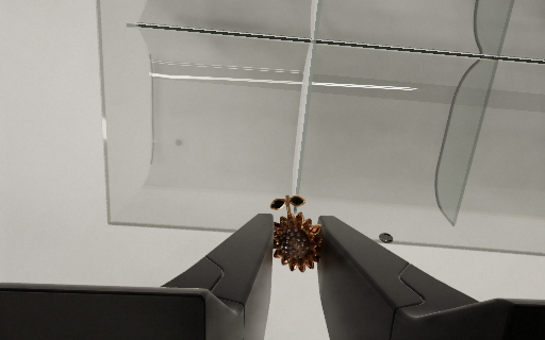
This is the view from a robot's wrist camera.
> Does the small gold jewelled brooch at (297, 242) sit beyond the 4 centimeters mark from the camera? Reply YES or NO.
YES.
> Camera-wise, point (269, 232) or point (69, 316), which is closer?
Point (69, 316).
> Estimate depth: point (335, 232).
9.4 centimeters.
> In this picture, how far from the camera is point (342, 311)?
8.4 centimeters.
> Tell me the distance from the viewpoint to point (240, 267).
7.2 centimeters.
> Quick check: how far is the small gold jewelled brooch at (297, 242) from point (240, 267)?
3.2 centimeters.
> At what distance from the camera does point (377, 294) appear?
6.6 centimeters.
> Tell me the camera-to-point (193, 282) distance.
6.5 centimeters.
